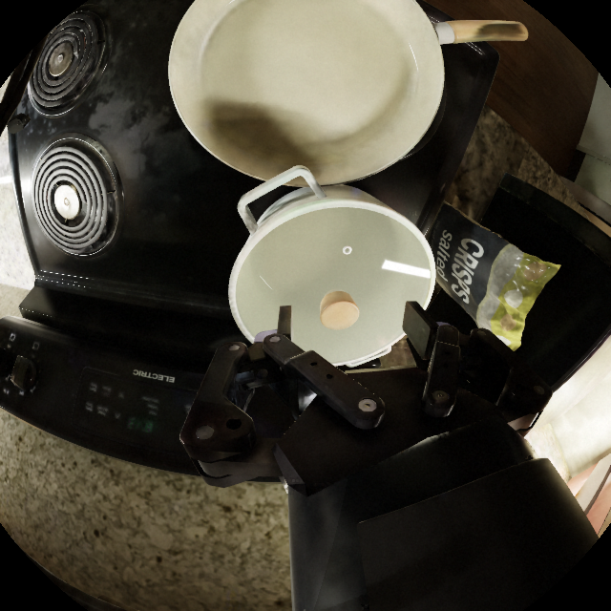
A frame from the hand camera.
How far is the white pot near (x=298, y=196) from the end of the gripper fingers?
6.1 in
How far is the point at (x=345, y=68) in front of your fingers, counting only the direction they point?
5.6 in
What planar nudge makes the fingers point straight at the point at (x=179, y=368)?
left: 8.0 in, then down: 5.5 in
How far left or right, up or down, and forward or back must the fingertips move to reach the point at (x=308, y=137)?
left: 0.7 in, then up: 5.8 in, then forward: 6.6 in
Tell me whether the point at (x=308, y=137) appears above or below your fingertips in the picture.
above
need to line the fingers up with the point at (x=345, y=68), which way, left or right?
right
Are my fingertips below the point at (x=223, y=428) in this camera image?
no
